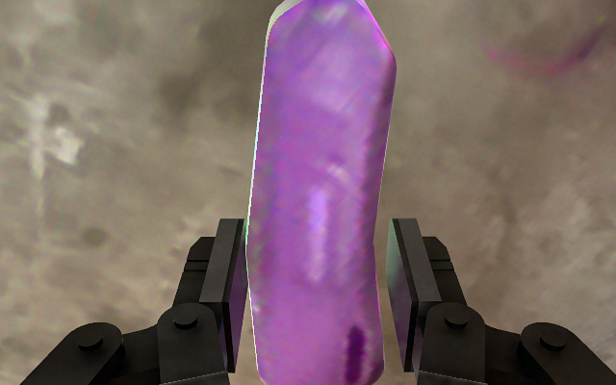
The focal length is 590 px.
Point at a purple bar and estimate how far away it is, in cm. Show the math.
Position in the image: (305, 263)
Edge pixels: (250, 189), (380, 195)
Span in the image = sqrt((380 - 250)^2 + (195 - 189)^2) = 130 px
Physical span: about 3.3 cm
Depth = focal length * physical span / span in the image = 590 * 3.3 / 130 = 15.0 cm
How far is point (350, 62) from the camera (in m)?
0.132
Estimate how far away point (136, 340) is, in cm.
12.5
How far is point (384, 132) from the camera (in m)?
0.142
